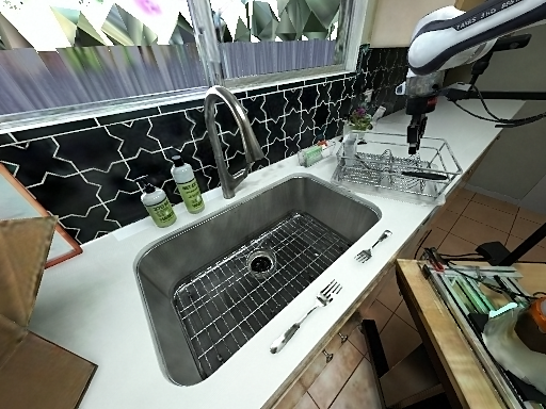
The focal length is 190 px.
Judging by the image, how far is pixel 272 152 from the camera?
93.1cm

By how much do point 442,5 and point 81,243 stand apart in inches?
62.69

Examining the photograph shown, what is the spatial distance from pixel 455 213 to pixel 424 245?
651mm

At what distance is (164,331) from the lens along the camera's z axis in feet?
1.52

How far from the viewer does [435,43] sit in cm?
40.2

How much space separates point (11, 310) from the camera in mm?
264

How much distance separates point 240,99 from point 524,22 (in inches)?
26.22

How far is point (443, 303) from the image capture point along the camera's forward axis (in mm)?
592

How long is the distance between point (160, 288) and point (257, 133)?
2.235 feet

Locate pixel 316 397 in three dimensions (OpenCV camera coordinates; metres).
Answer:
(0.213, 0.955, 0.949)

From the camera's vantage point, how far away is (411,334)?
44.60 inches

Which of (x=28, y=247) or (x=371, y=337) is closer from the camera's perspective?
(x=28, y=247)

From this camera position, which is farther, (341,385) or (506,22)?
(341,385)

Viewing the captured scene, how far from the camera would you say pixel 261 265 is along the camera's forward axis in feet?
2.74

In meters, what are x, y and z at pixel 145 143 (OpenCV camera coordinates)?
(-0.388, -0.187, 0.585)

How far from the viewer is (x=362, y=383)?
97.9 cm

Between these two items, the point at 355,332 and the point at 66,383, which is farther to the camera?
the point at 355,332
